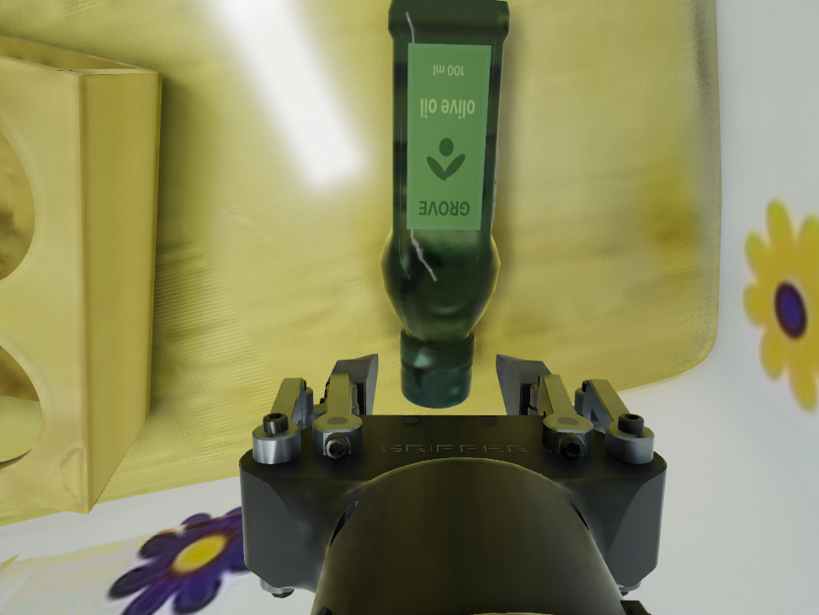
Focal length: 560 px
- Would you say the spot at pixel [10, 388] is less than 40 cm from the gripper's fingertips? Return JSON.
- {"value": true}
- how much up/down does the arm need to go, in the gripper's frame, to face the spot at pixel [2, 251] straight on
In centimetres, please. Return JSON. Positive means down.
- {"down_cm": -4.6}
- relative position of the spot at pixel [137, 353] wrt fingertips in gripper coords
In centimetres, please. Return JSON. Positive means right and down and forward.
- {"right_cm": -13.0, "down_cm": -0.2, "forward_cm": 0.7}
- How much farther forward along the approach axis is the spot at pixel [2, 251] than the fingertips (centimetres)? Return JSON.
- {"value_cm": 0.7}
